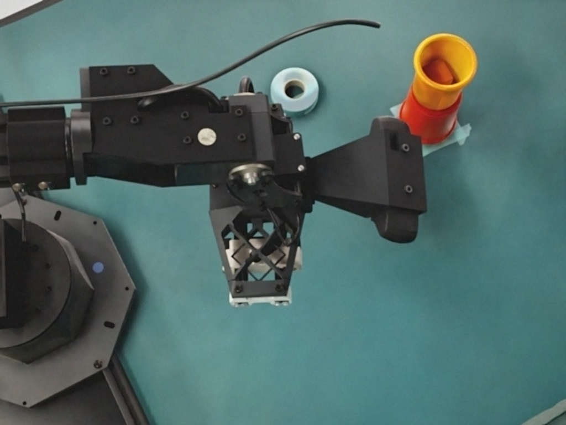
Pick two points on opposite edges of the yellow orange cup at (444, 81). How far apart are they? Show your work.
True size ≈ 7.6 cm
Endpoints: (443, 108), (446, 34)
Size in the image = sqrt((446 - 443)^2 + (108 - 34)^2) = 74 px
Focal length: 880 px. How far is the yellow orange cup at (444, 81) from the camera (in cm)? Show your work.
Depth = focal length * true size / size in the image = 880 * 7.6 / 74 = 90.4 cm
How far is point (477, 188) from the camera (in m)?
0.94
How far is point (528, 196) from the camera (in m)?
0.94
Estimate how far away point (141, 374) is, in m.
0.88
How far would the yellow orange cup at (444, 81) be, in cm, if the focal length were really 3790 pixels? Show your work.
Depth = focal length * true size / size in the image = 3790 * 7.6 / 74 = 389.2 cm
